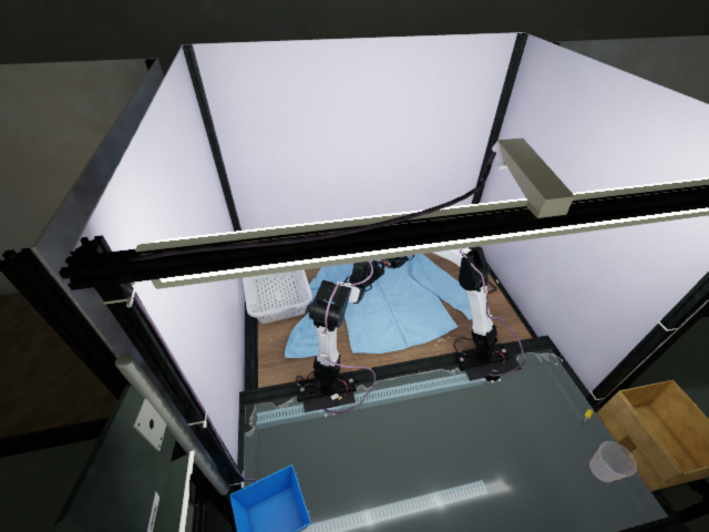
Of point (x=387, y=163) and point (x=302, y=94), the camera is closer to point (x=302, y=94).
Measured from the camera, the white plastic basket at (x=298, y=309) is 1.51 m away.
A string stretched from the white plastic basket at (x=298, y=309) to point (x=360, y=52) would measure 1.01 m.
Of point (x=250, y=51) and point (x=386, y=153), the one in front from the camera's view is point (x=250, y=51).
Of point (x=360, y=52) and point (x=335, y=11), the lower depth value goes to point (x=360, y=52).
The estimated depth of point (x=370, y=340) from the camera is 1.47 m.
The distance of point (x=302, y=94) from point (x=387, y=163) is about 0.48 m.
